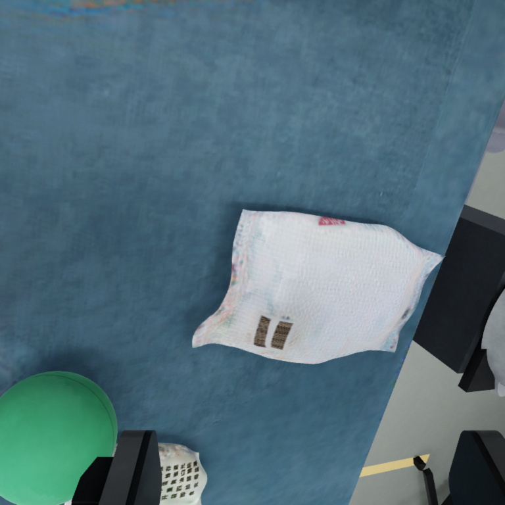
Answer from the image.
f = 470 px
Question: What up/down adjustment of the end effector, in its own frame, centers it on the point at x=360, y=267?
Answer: 5.1 centimeters down

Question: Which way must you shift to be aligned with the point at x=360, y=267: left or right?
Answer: right

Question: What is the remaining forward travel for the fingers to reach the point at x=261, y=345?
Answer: 15.2 centimeters

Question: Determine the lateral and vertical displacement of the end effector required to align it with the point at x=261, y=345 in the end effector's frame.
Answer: 0.7 centimeters left, 9.0 centimeters down

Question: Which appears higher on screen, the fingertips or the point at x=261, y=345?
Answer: the point at x=261, y=345

